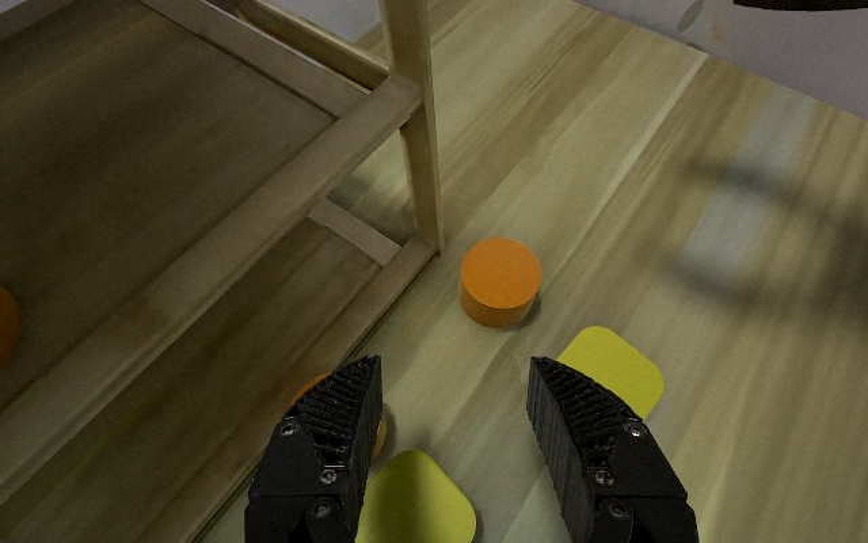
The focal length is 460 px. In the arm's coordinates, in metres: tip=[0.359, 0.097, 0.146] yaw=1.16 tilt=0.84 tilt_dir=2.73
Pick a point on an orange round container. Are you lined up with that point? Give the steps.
Orange round container: at (486, 321)
Spot straight below the gripper: (447, 424)
Offset right in the picture ≈ 0.026 m
Offset up in the picture ≈ 0.063 m
Picture right, in the arm's axes = (cos(yaw), sin(yaw)) = (cos(1.16), sin(1.16)) = (0.399, 0.917)
Picture up, in the arm's axes = (-sin(yaw), cos(yaw)) = (-0.917, 0.399)
Move = offset right × picture right + offset up × picture up = 0.026 × (0.399, 0.917) + 0.063 × (-0.917, 0.399) = (-0.047, 0.049) m
Target = tip + move = (0.359, 0.097) + (-0.047, 0.049) = (0.312, 0.146) m
Distance to move = √((-0.047)² + 0.049²) = 0.068 m
Lined up (within 0.02 m)? 0.068 ≥ 0.02, so no
